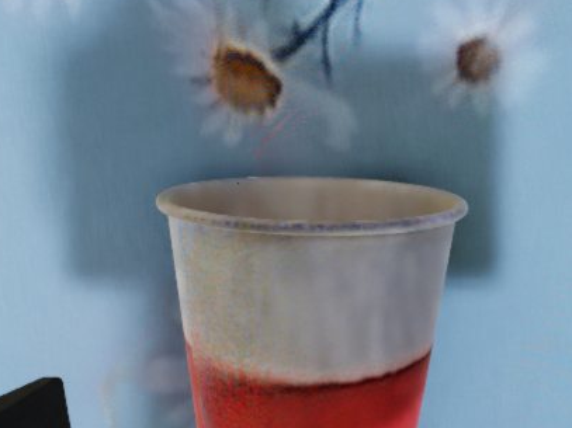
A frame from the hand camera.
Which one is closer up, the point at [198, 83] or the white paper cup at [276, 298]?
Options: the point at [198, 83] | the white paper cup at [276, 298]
the white paper cup at [276, 298]
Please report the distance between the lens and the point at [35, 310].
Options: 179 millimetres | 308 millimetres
179 millimetres
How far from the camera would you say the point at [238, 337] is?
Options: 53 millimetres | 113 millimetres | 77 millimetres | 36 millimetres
113 millimetres
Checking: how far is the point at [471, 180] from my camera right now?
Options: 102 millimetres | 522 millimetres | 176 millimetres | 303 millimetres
176 millimetres
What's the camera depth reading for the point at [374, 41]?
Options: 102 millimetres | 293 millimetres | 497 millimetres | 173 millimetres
173 millimetres
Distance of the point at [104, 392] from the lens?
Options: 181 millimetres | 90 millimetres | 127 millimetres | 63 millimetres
181 millimetres
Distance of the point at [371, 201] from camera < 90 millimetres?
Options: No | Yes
No
